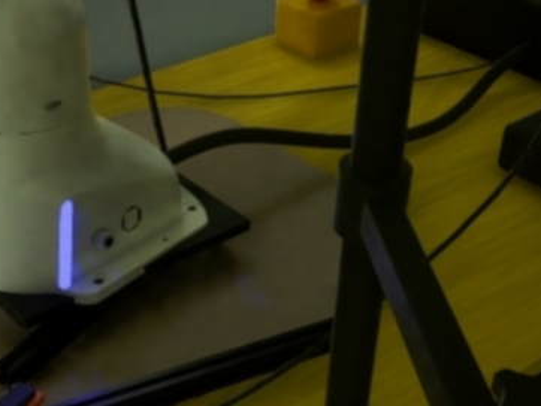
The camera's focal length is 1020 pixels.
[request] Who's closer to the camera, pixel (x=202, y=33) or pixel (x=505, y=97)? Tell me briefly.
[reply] Pixel (x=505, y=97), by the look of it.
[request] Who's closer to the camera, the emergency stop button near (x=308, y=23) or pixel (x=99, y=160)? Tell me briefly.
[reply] Pixel (x=99, y=160), by the look of it.
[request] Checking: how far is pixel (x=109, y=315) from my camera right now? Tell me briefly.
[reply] 83.1 centimeters from the camera.
